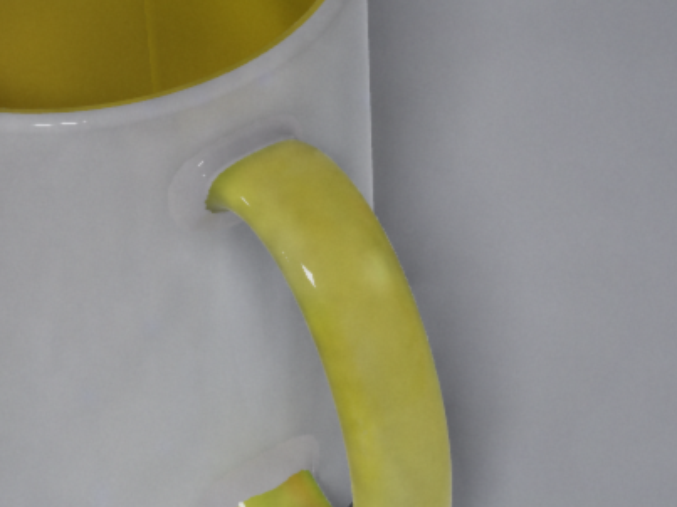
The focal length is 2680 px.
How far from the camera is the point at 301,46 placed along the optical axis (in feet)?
1.158

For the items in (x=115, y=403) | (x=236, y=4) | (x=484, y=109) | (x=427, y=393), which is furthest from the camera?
(x=484, y=109)

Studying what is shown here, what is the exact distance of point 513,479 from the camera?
0.422 metres

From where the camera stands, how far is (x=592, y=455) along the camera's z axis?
16.75 inches

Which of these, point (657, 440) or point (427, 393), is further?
point (657, 440)

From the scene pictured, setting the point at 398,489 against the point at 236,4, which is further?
the point at 236,4

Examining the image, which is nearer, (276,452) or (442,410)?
(442,410)

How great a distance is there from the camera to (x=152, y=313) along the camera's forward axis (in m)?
0.364

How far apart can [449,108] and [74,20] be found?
0.303 feet

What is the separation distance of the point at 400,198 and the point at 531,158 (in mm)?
26

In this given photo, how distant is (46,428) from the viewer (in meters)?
0.377

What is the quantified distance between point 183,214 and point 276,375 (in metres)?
0.038

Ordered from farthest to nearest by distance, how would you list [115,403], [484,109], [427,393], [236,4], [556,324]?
1. [484,109]
2. [556,324]
3. [236,4]
4. [115,403]
5. [427,393]

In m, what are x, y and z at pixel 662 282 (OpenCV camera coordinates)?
(0.055, 0.005, 0.456)

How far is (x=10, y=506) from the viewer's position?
0.390 metres

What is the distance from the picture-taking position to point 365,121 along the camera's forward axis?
0.383 m

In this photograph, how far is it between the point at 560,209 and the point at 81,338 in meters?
0.131

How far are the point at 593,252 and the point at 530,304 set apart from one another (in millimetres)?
17

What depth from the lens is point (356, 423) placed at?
34.3 cm

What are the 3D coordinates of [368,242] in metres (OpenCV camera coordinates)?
(0.004, -0.001, 0.342)

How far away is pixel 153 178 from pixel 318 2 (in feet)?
0.109

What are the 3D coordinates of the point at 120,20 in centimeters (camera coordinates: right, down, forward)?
(-3.5, -3.7, 42.7)

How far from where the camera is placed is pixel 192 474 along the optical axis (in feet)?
1.267
